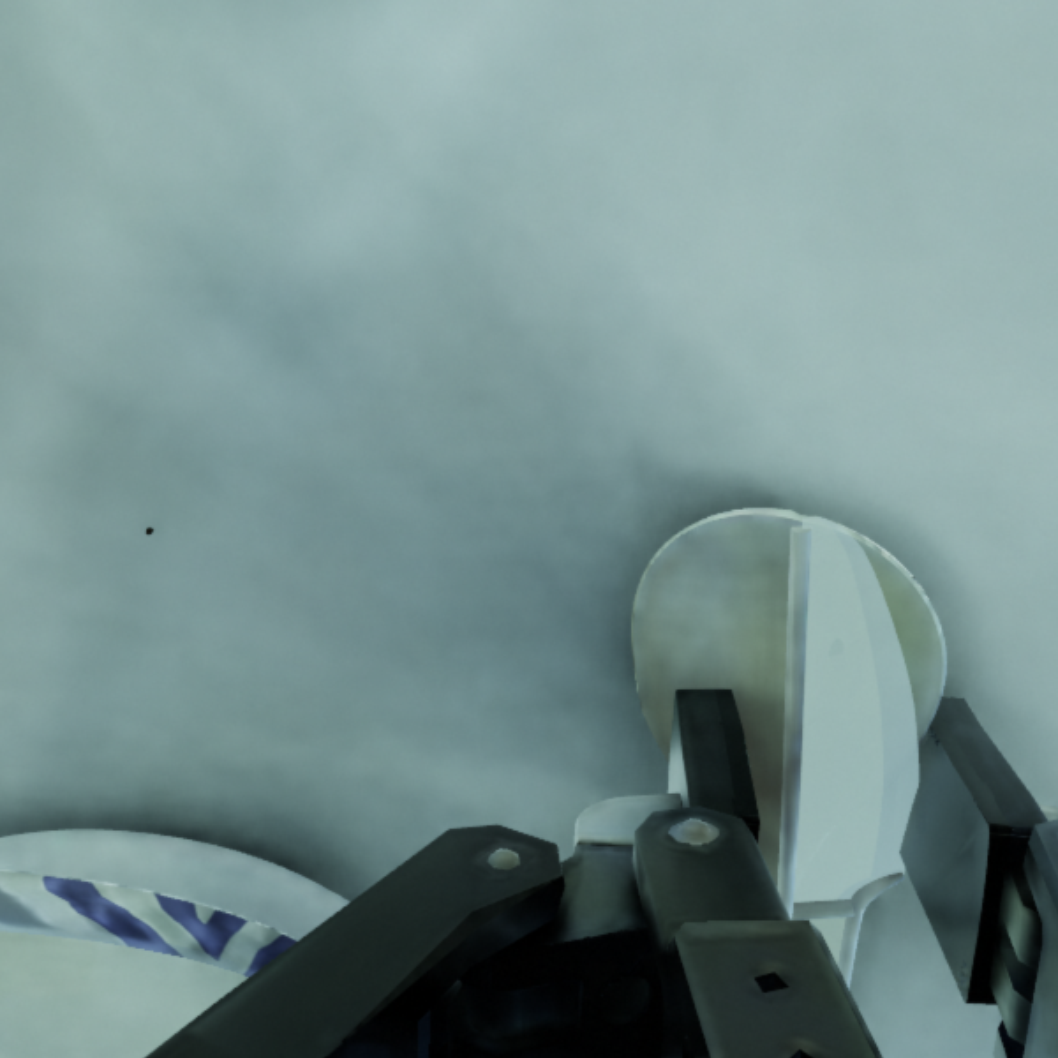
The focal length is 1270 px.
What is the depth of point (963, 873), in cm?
14.0
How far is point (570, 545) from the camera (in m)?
0.158
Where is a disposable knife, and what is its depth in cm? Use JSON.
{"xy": [868, 727], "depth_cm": 15.2}
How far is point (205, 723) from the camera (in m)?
0.174
